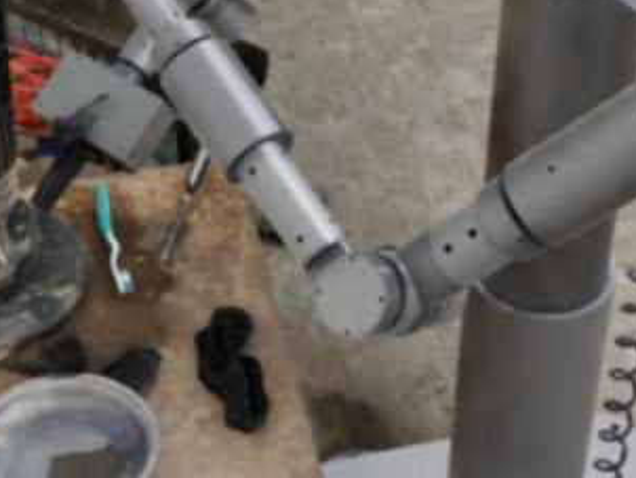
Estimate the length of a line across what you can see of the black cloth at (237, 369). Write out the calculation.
True span ≈ 6.7 cm
Edges: (198, 378), (260, 365)
Span in the image = √((260 − 198)² + (378 − 365)²) = 63 px
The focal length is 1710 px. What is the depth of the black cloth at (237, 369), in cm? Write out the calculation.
Distance = focal length × true span / span in the image = 1710 × 6.7 / 63 = 181.9 cm
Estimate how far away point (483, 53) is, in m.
3.492
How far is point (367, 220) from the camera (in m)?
3.097
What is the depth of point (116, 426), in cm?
173.3
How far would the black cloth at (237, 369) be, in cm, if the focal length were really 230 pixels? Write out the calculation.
Distance = focal length × true span / span in the image = 230 × 6.7 / 63 = 24.5 cm
